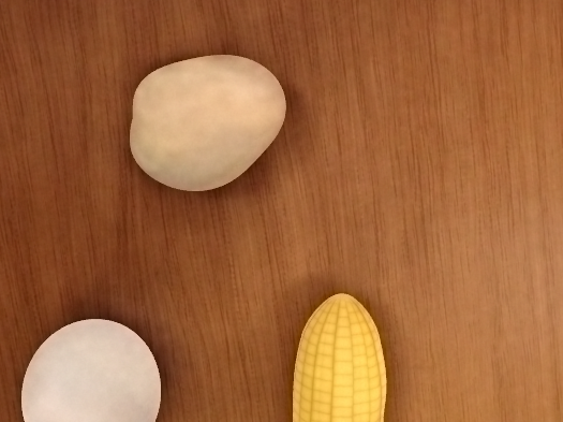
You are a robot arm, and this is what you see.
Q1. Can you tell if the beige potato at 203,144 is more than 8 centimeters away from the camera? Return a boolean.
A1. true

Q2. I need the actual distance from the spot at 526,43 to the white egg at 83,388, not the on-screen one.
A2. 19.0 centimeters

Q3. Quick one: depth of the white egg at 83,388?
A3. 15.1 centimeters

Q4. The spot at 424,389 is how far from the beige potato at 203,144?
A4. 12.4 centimeters

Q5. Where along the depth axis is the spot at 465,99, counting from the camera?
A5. 16.6 centimeters

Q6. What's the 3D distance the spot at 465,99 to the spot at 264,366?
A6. 12.8 centimeters

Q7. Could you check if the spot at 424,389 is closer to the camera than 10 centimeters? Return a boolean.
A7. false

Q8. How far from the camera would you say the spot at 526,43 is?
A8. 16.2 centimeters

